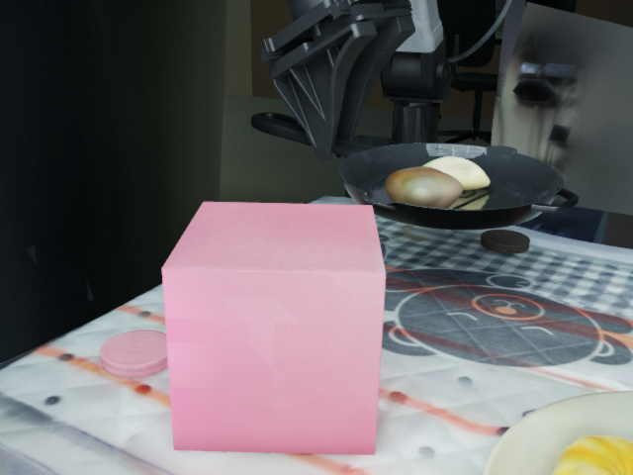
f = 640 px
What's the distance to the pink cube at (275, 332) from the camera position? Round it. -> Estimated at 29 cm.
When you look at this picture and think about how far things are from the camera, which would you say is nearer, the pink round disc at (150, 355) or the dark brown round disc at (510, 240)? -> The closer one is the pink round disc.
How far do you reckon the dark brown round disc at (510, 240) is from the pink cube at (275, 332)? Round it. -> That's roughly 35 cm.
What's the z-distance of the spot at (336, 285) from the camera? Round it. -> Roughly 28 cm from the viewpoint.
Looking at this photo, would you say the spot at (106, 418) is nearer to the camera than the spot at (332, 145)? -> Yes
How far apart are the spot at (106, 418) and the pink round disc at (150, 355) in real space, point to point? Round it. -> About 5 cm apart.
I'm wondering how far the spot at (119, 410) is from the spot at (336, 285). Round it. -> approx 15 cm
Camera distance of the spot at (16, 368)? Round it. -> Estimated at 39 cm.
